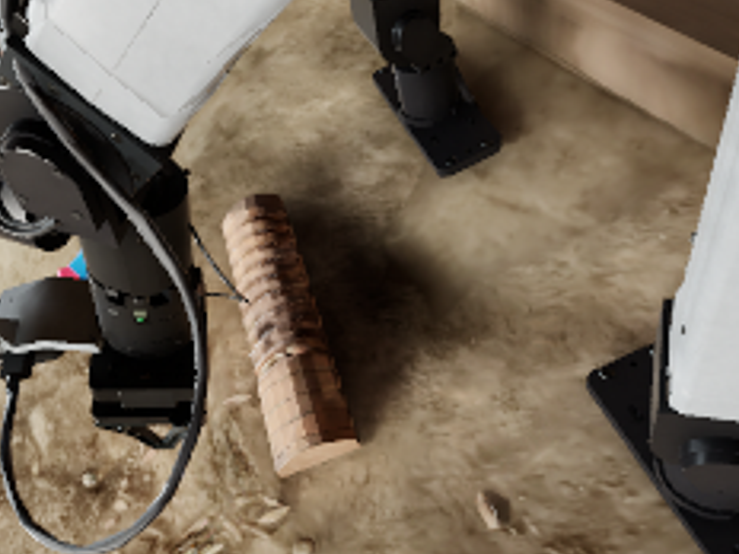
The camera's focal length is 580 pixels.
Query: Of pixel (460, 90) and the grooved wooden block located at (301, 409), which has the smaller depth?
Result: the grooved wooden block located at (301, 409)
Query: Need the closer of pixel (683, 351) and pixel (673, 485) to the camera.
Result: pixel (683, 351)
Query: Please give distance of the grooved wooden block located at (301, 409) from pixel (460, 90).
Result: around 391 mm
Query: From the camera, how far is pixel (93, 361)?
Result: around 329 mm
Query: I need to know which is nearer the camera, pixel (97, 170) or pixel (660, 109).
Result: pixel (97, 170)
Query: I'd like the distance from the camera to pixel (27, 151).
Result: around 205 mm
